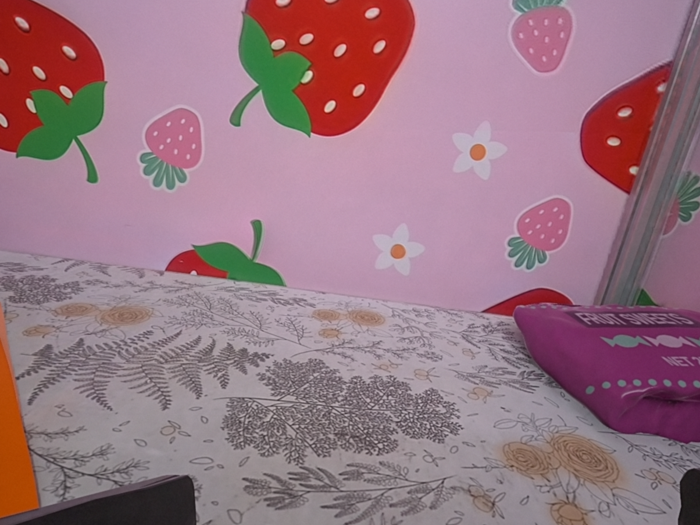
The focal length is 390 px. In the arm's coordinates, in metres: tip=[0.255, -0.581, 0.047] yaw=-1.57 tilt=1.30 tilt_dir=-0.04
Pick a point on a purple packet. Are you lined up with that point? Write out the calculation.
Purple packet: at (622, 364)
Where the gripper would land, going straight down: below the picture
Error right in the picture ≈ 0.187 m
Error up in the picture ≈ 0.208 m
Picture right, in the arm's axes = (cos(yaw), sin(yaw)) = (cos(-1.57), sin(-1.57)) = (0.001, -1.000)
Picture up, in the arm's axes = (-sin(yaw), cos(yaw)) = (1.000, 0.001)
Move = error right × picture right + error up × picture up = 0.187 × (0.001, -1.000) + 0.208 × (1.000, 0.001) = (0.208, -0.187) m
New position = tip + move = (0.255, -0.581) + (0.208, -0.187) = (0.463, -0.768) m
Length of the move = √(0.208² + (-0.187)²) = 0.280 m
Lined up (within 0.02 m)? 0.280 ≥ 0.02, so no
